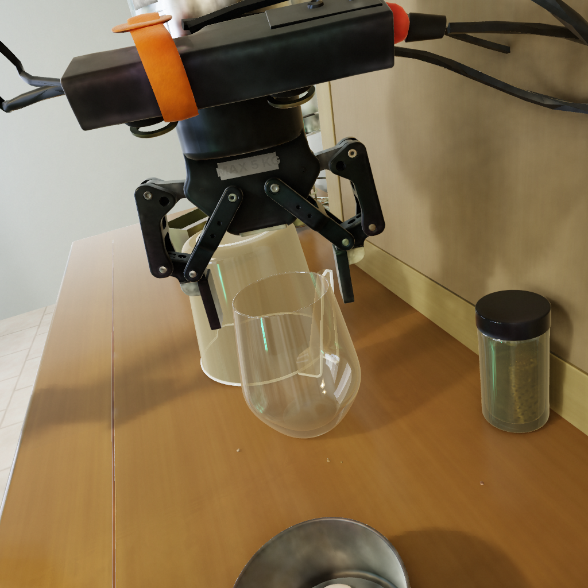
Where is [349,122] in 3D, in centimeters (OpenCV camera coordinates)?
(6.1, -18.6, 56.1)

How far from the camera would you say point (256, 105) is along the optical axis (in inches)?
10.62

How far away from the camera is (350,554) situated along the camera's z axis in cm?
26.5

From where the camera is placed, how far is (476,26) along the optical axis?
8.63 inches

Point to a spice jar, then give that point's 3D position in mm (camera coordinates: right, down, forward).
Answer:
(521, 403), at (145, 70, 331)

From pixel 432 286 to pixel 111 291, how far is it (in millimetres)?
471

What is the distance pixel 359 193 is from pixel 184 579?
24.8 centimetres

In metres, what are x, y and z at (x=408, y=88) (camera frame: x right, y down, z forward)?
(0.096, -0.172, 0.432)

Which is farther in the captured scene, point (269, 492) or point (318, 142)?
point (318, 142)

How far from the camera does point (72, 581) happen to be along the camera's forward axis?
1.019 ft

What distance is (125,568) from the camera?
0.311 m

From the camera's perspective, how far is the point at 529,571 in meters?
0.261

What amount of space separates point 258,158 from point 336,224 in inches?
2.46

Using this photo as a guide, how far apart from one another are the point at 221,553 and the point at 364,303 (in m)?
0.308

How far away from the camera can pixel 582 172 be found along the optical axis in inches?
11.21

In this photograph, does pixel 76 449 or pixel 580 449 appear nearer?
pixel 580 449

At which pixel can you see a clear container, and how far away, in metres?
[282, 371], 0.335 metres

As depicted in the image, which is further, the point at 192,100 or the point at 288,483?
the point at 288,483

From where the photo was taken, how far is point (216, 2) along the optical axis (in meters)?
0.244
